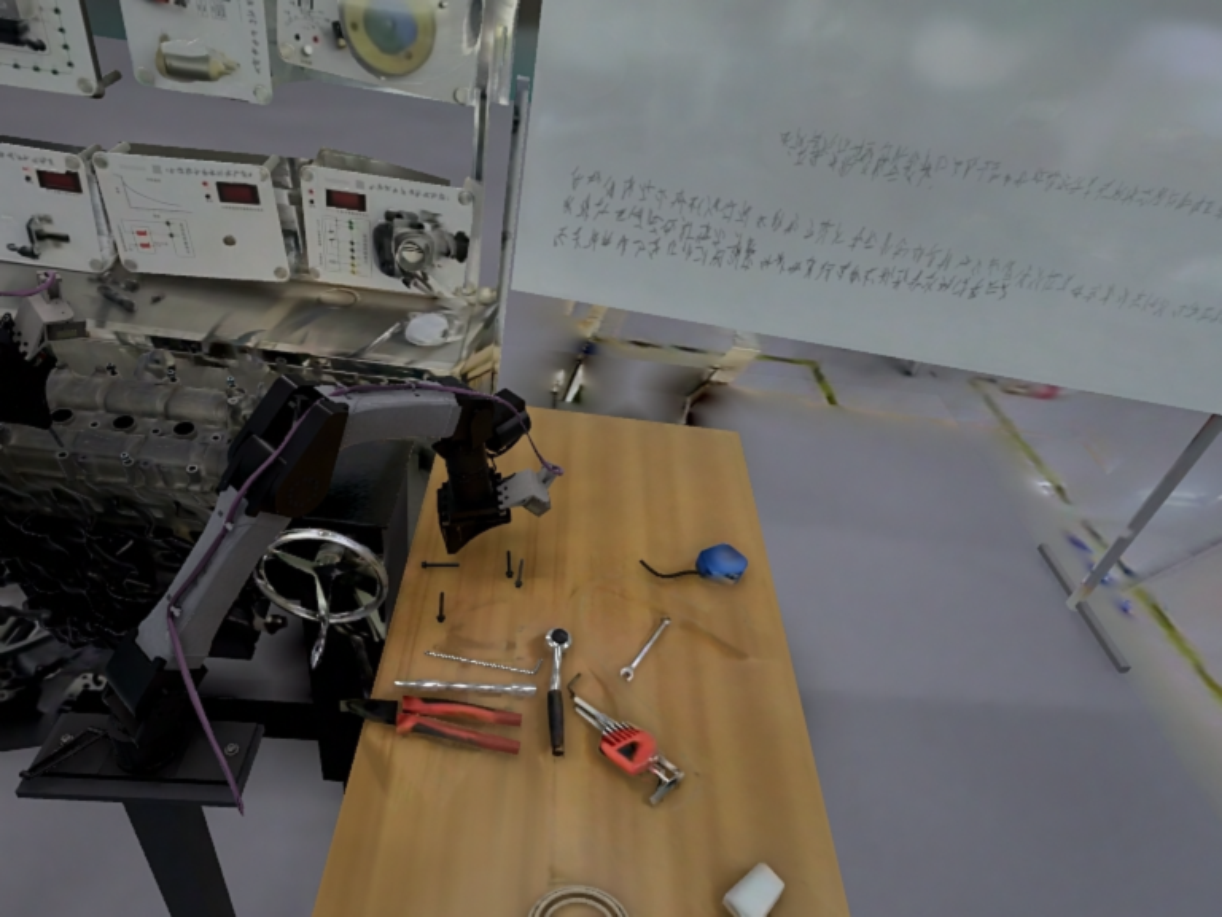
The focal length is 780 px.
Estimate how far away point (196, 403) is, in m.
1.119
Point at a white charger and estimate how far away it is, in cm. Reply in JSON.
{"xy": [766, 885], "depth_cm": 85.8}
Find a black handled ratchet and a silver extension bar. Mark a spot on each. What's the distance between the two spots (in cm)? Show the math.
Black handled ratchet: pixel (557, 737), depth ≈ 97.1 cm
Silver extension bar: pixel (517, 690), depth ≈ 102.5 cm
Offset across the image ≈ 7.1 cm
Depth offset = 102.5 - 97.1 = 5.4 cm
Total distance = √(offset across the image² + depth offset²) = √(7.1² + 5.4²) = 8.9 cm
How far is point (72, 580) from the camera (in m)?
1.254
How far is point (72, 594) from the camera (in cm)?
129.2
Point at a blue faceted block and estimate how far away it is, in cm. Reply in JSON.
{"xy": [712, 564], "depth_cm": 123.3}
